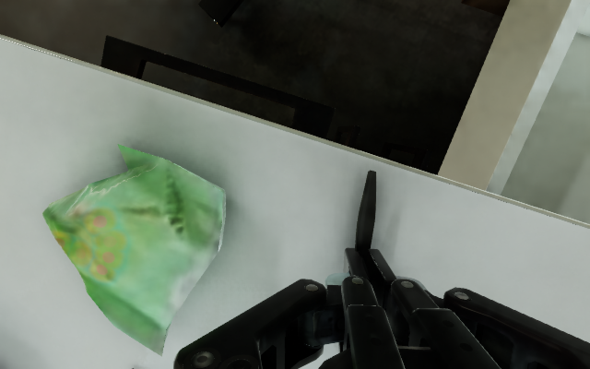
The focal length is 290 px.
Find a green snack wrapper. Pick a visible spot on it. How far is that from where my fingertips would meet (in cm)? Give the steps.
Where the fingertips would meet: pixel (359, 265), depth ≈ 16.2 cm
Green snack wrapper: pixel (144, 218), depth ≈ 14.5 cm
Ahead = object depth - fingertip depth = 14.5 - 16.2 = -1.7 cm
Right of the fingertips ≈ -11.0 cm
Down from the fingertips ≈ -2.8 cm
Distance = sqrt(ahead^2 + right^2 + down^2) = sqrt((-1.7)^2 + (-11.0)^2 + (-2.8)^2) = 11.5 cm
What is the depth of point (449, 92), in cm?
96.9
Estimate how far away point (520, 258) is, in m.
0.170
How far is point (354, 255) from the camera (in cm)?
14.8
